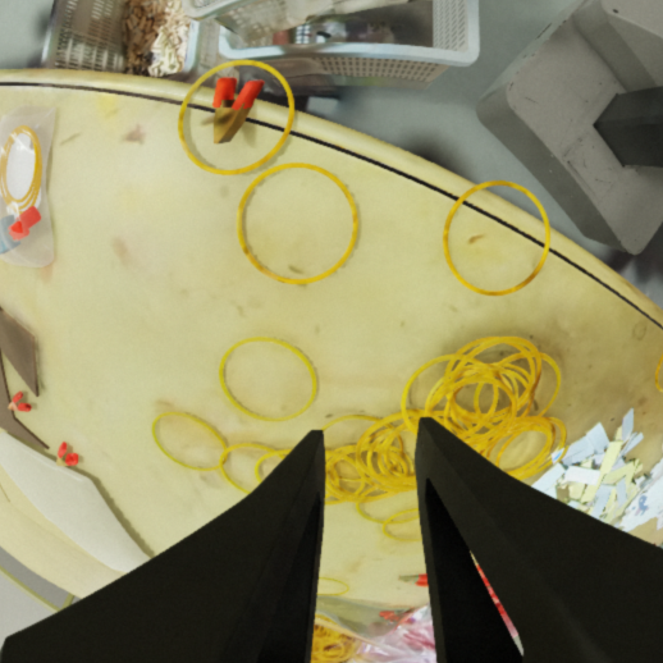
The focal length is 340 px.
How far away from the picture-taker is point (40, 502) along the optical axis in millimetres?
244

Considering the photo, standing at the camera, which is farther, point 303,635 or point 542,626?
point 303,635

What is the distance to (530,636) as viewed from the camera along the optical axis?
20 mm

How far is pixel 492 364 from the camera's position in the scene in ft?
0.47

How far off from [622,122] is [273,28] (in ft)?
2.05

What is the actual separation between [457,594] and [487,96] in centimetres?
81.2

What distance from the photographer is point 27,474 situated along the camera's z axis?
22.5 centimetres

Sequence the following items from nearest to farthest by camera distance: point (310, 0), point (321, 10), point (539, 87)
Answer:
point (310, 0)
point (321, 10)
point (539, 87)

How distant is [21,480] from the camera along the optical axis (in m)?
0.24

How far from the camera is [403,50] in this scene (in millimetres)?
391

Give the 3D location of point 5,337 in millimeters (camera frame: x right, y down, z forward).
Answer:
(-228, 7, 164)

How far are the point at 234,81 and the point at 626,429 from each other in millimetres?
281

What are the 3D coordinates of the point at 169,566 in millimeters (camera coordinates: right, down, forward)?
(-18, 26, 29)

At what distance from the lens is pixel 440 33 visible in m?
0.49

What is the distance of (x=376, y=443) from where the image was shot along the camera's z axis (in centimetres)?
16.3

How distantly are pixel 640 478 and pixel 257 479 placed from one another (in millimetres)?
291

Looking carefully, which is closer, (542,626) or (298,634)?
(542,626)
